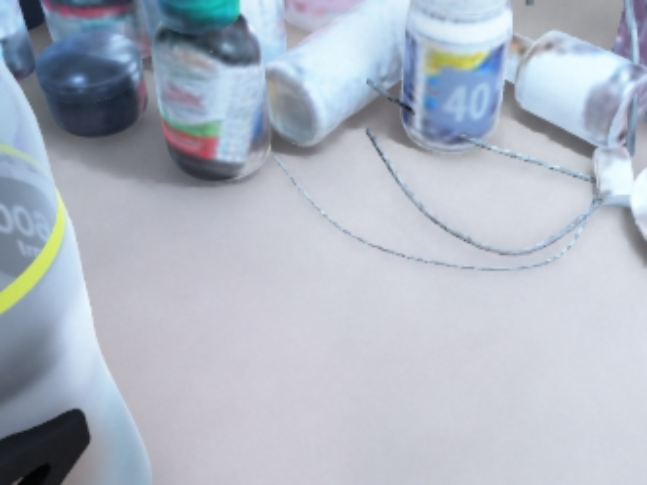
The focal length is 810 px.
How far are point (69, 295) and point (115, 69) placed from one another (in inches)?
11.76

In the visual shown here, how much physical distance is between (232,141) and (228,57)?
50mm

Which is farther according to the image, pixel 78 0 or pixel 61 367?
pixel 78 0

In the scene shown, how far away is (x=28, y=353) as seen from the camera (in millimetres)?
205

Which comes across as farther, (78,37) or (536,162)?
(78,37)

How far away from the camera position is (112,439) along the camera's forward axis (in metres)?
0.264

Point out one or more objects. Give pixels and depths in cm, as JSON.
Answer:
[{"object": "pill bottle", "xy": [197, 106], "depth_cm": 42.7}, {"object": "white bottle", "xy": [439, 67], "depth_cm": 43.8}]

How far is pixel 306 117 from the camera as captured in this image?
46.2cm

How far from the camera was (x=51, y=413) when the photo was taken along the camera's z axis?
0.227 metres

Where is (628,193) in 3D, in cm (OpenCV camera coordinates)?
(16.9, -2.7, 43.8)

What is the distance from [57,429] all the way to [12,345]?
0.038m

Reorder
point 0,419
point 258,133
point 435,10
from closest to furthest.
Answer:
1. point 0,419
2. point 435,10
3. point 258,133

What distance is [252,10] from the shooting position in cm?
48.0

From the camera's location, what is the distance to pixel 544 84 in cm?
47.1

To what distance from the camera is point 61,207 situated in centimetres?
21.2

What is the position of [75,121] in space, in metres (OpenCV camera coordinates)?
(-0.149, -0.073, 0.491)

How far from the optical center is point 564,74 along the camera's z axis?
46.4 cm

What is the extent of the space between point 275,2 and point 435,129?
0.407 feet
